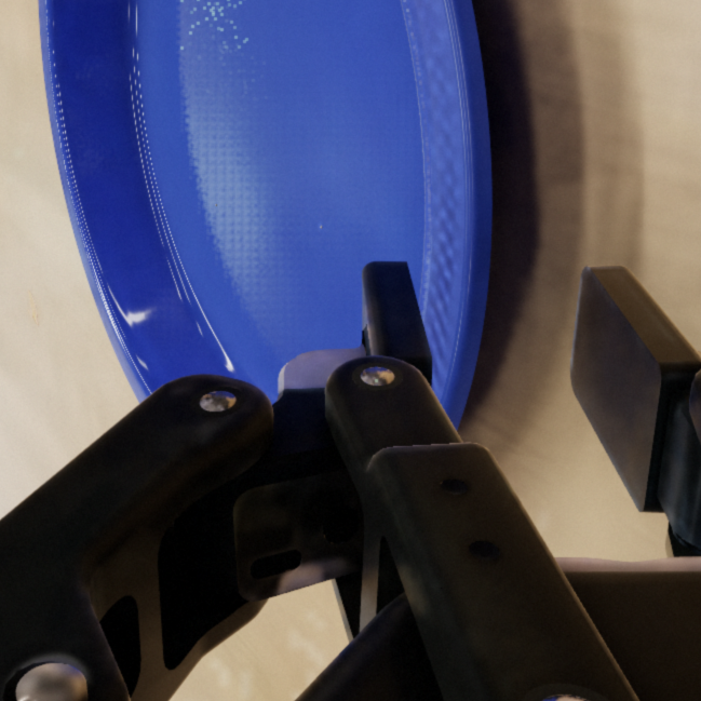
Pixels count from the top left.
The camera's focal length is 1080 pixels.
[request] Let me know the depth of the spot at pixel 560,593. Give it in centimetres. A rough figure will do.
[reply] Its depth is about 9 centimetres.
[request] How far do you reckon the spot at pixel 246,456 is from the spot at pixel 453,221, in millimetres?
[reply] 84 millimetres or so.
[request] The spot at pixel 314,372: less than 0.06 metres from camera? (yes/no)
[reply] No.
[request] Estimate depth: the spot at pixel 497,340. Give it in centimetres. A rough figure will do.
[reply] Around 22 centimetres.
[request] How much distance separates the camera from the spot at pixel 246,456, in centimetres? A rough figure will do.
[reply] Depth: 12 centimetres.
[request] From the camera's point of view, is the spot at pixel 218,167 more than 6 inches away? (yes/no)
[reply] Yes.
